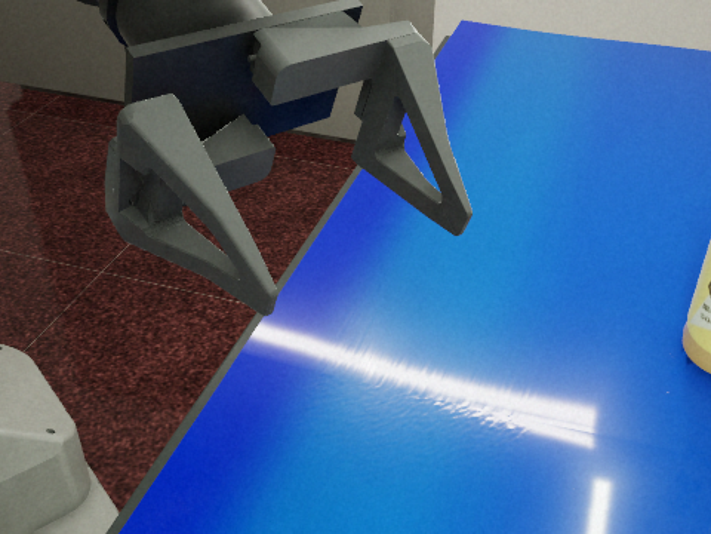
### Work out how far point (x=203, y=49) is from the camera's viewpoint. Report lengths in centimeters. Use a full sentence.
Point (x=203, y=49) is at a depth of 31.6cm.

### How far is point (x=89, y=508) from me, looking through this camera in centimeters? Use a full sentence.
The camera is separated from point (x=89, y=508) by 104.5cm.

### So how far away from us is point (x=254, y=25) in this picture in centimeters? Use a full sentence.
The camera sees point (x=254, y=25) at a depth of 32.5cm.

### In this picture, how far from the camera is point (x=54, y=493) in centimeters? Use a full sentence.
Relative to the camera, point (x=54, y=493) sits at a depth of 100.7cm.

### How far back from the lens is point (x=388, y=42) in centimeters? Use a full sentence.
The camera is separated from point (x=388, y=42) by 34.0cm.

